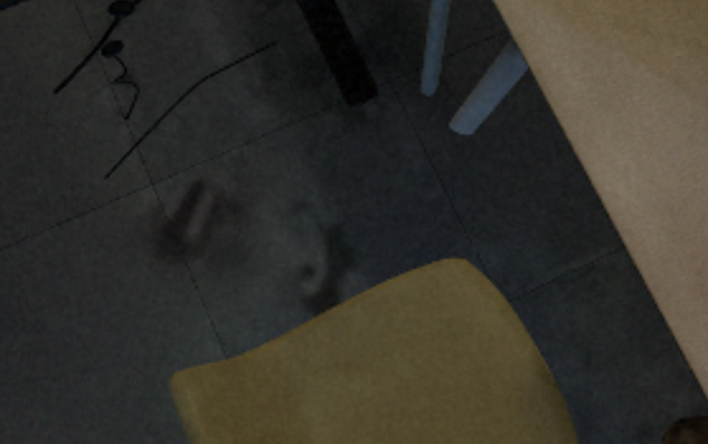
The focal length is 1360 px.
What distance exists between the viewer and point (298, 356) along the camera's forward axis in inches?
89.38

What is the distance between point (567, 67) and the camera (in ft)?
7.008

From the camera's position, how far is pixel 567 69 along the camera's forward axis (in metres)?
2.135

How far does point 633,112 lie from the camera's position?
2.107 metres

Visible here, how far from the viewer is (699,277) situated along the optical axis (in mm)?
2024

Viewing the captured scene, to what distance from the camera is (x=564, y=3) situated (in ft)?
7.116

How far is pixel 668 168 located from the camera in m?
2.077

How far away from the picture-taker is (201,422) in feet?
6.595

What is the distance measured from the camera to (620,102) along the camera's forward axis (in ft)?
6.934
